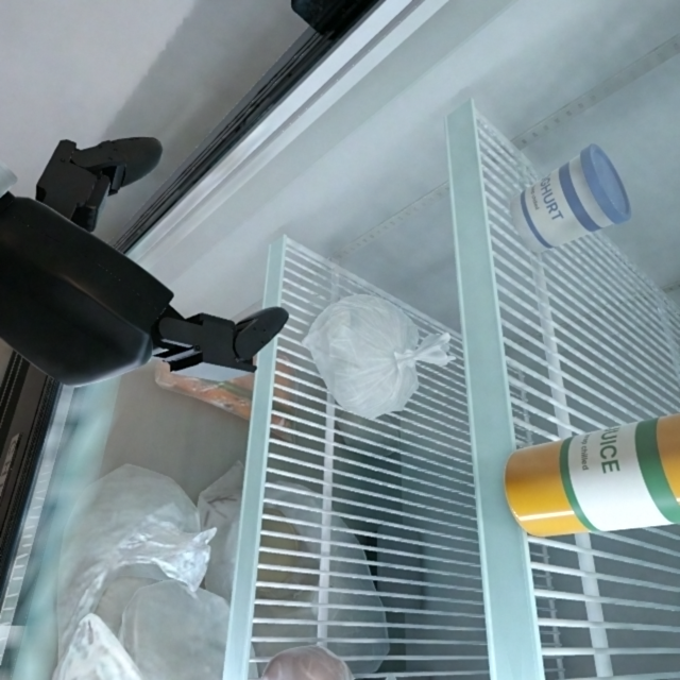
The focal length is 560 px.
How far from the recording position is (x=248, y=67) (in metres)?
0.798

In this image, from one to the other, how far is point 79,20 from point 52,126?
0.700 ft

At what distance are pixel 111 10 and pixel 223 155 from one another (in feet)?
1.062

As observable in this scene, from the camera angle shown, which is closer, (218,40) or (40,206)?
(40,206)

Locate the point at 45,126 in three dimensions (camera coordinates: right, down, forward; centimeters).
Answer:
(-47.7, -34.4, 90.8)

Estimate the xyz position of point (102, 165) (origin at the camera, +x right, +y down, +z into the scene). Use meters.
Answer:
(-0.120, -0.088, 0.283)

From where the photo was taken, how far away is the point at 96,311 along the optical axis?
0.231 meters

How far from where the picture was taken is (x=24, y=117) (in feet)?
2.929

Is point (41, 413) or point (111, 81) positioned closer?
point (41, 413)

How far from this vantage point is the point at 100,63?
31.59 inches

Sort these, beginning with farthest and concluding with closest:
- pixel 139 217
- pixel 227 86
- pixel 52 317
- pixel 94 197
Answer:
pixel 227 86
pixel 139 217
pixel 94 197
pixel 52 317

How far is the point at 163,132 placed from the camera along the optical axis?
2.975ft

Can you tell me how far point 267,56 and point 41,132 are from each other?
413 millimetres

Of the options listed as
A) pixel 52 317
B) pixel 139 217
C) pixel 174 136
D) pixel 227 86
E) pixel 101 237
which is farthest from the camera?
pixel 101 237

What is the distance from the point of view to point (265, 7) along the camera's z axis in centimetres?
72.2

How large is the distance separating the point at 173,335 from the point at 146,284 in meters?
0.026

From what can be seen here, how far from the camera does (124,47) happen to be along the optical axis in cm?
77.9

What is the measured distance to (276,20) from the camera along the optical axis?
0.736m

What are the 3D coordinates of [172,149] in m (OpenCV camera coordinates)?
(-0.279, -0.318, 0.937)

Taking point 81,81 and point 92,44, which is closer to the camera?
point 92,44

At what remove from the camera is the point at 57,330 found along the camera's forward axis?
0.241 m

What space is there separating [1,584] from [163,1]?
0.744 metres

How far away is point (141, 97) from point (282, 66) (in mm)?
408
